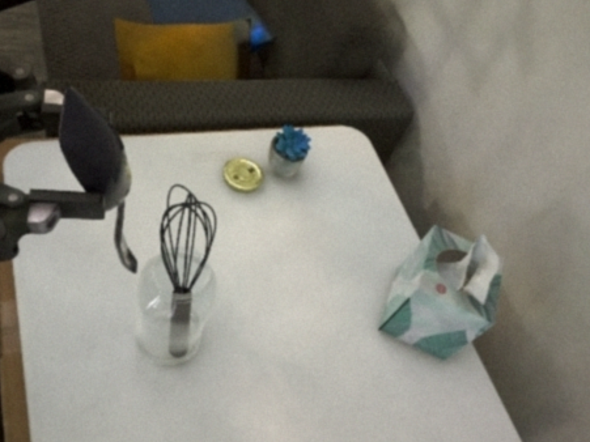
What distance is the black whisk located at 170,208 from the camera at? 48.9cm
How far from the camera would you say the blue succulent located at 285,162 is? 83.6cm
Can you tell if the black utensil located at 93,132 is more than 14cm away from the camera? yes
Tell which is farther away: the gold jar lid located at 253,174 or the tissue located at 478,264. the gold jar lid
